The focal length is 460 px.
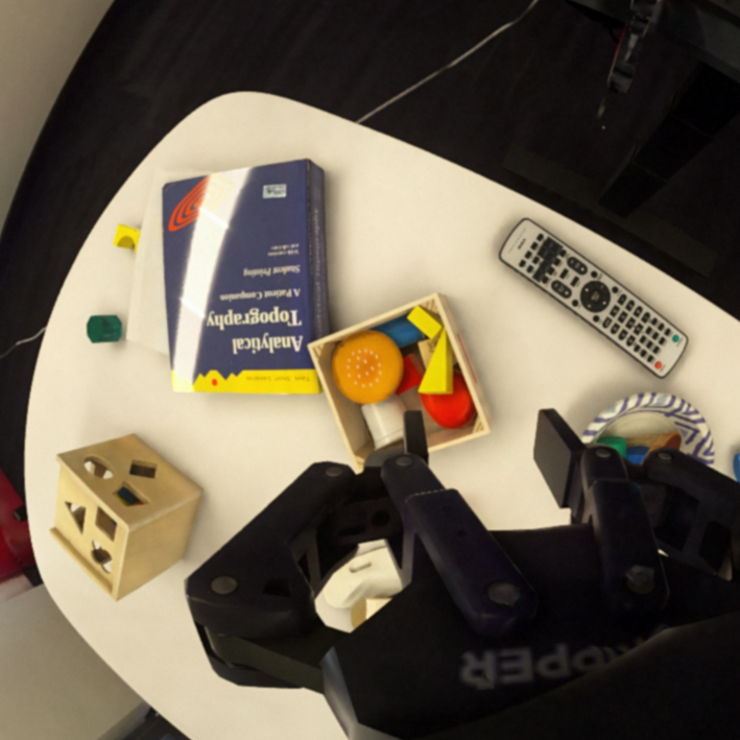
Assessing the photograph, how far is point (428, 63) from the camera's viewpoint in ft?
3.635

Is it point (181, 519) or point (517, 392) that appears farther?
point (181, 519)

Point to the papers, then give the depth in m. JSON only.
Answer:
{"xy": [152, 324], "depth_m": 0.496}

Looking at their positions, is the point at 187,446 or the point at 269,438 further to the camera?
the point at 187,446

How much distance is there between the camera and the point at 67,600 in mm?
732

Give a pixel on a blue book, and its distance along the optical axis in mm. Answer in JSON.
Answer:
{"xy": [224, 222], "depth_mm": 452}

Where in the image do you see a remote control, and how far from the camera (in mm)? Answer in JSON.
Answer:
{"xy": [558, 278], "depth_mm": 390}

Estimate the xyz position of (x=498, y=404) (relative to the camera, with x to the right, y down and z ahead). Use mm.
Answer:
(127, 36, 442)

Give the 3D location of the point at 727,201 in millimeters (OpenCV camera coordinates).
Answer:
(979, -422, 912)

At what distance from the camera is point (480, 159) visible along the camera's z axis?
43.58 inches

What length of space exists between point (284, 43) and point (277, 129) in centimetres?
111.3

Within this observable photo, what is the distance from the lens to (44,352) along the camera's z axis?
2.131ft

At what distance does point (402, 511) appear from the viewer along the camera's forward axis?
0.341 ft

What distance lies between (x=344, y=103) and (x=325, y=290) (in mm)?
1012

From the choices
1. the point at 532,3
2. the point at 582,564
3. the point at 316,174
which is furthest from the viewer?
the point at 532,3

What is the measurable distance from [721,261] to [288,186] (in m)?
1.149

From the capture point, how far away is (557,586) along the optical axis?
7.5 centimetres

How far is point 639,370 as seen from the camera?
39.6 cm

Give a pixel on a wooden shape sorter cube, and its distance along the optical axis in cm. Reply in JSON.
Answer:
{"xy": [165, 527], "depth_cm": 50.6}

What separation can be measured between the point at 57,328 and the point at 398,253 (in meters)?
0.575

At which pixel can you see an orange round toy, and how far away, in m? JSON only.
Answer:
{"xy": [366, 359], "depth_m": 0.420}

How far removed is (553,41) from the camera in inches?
38.97
